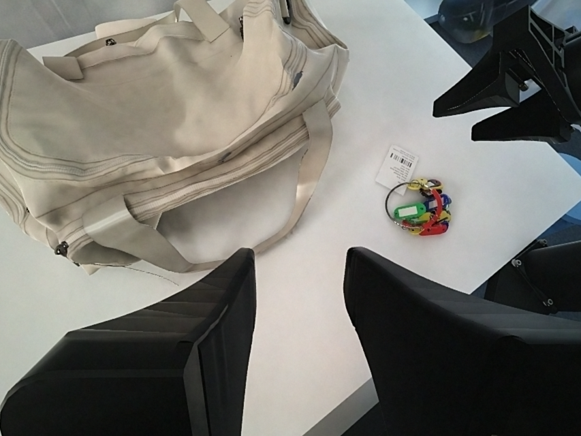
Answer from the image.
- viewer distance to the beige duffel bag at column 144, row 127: 11.7 inches
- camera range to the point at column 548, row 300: 17.1 inches
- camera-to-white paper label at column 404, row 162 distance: 19.3 inches
